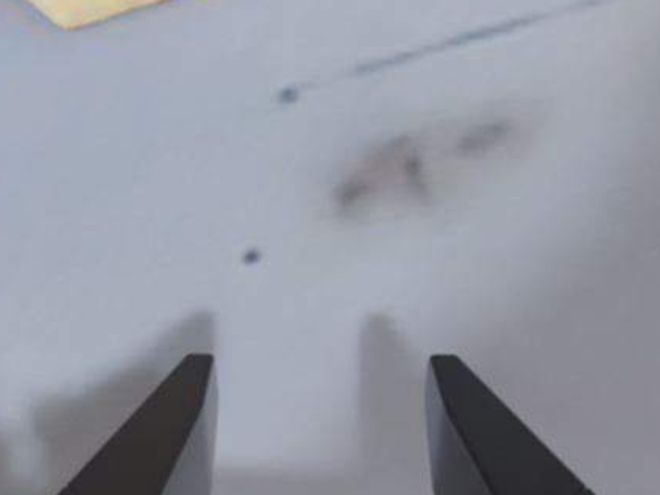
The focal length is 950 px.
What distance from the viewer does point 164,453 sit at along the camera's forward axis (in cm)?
11.0

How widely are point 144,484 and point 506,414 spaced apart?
0.046 meters

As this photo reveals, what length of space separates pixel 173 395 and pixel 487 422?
0.132 ft

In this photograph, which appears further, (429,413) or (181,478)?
(429,413)

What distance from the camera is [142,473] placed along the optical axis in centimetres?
10.6

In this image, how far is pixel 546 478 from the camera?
106mm

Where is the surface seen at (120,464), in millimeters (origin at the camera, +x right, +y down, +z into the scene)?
(-24, 25, 108)

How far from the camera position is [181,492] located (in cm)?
11.4

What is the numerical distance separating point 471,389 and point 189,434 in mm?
38

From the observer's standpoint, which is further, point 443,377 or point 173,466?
point 443,377

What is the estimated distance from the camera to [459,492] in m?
0.118

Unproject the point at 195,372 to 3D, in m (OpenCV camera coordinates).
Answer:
(-0.018, 0.017, 0.130)

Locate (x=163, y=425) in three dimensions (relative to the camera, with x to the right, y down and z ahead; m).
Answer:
(-0.020, 0.022, 0.116)

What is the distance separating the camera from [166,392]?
124 millimetres

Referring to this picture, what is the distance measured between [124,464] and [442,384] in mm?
44

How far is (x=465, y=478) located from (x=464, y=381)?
0.017 m

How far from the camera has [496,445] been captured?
11.3cm

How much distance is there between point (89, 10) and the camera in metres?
0.151

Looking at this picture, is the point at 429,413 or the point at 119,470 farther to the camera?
the point at 429,413

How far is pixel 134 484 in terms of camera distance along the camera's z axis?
10.4cm
